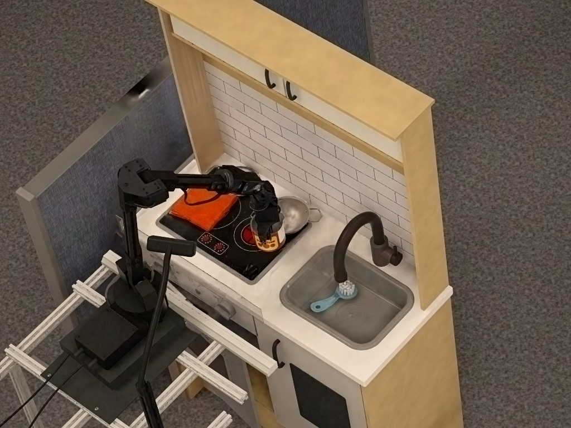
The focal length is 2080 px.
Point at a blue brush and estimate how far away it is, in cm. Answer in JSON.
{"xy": [347, 292], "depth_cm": 425.5}
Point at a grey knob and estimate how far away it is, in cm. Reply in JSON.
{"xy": [227, 311], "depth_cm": 426.6}
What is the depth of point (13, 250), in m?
5.193
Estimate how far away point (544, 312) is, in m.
4.882
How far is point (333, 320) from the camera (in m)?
4.232
